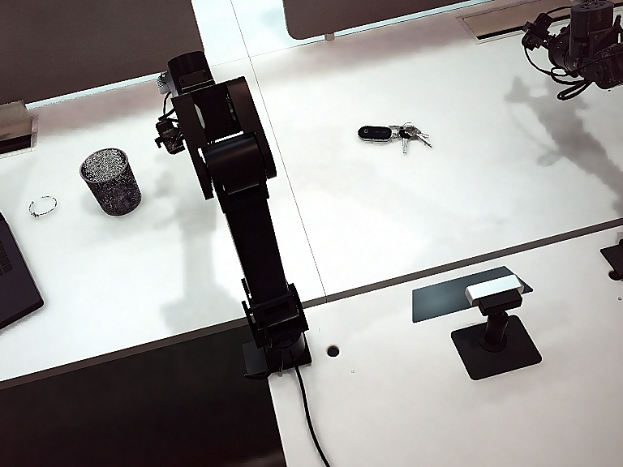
Q: Could you estimate how far the mesh pen pot seen at <126, 199> is from the camera (m)? Just the number.
A: 1.16
Q: camera to pixel <128, 4> distance pls
Answer in m. Just the number.
A: 1.24
Q: Distance from the mesh pen pot seen at <126, 199> to pixel <443, 197> (m)? Just the number.
A: 0.60
Q: i need the depth for pixel <443, 197>
Answer in m. Just the number.
A: 1.10
